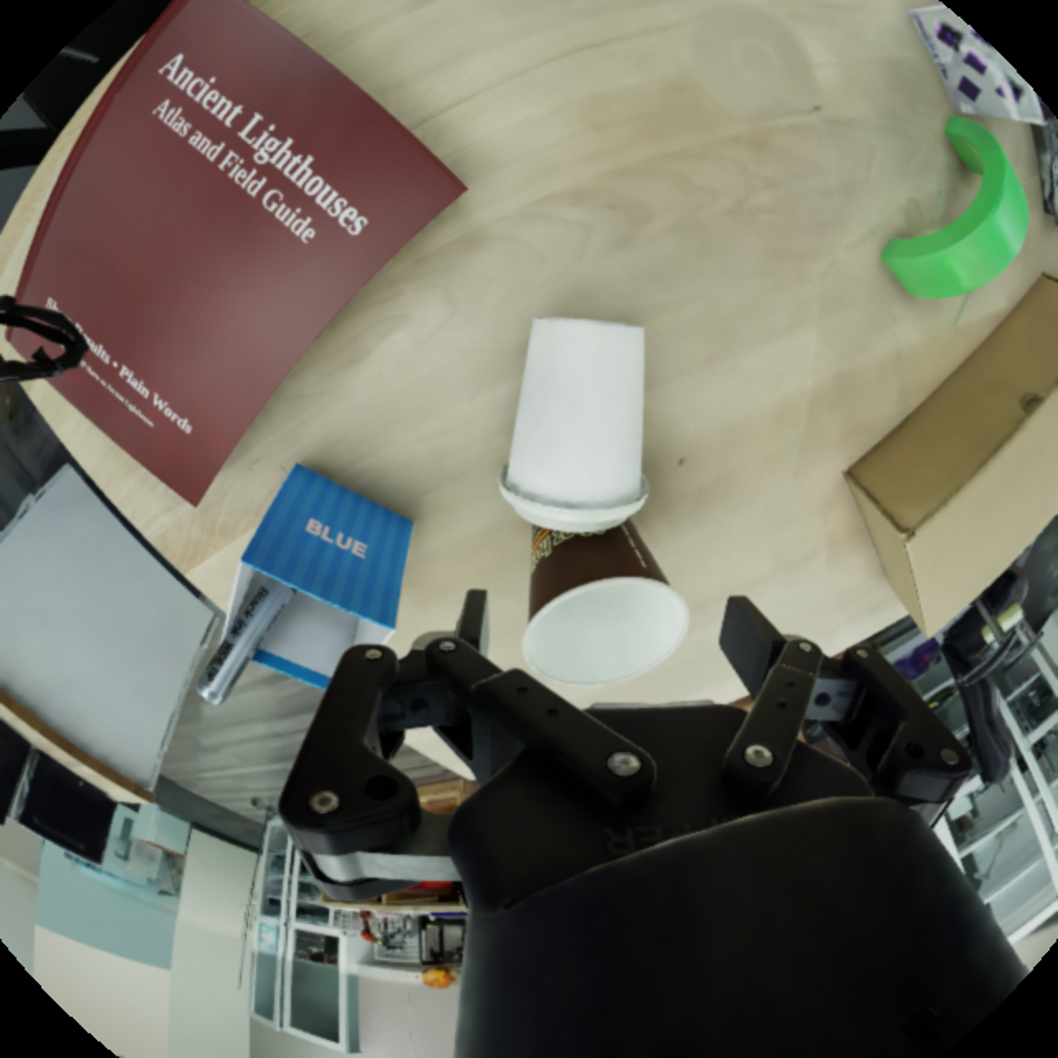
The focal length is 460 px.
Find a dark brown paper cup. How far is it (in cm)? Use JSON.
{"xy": [571, 632], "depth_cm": 28.1}
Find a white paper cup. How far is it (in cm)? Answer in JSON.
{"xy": [599, 412], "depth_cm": 19.8}
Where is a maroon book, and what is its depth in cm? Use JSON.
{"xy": [237, 138], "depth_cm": 11.9}
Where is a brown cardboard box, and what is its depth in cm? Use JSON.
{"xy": [972, 481], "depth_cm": 21.7}
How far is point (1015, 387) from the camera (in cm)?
19.7
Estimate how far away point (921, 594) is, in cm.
28.6
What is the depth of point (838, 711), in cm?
10.7
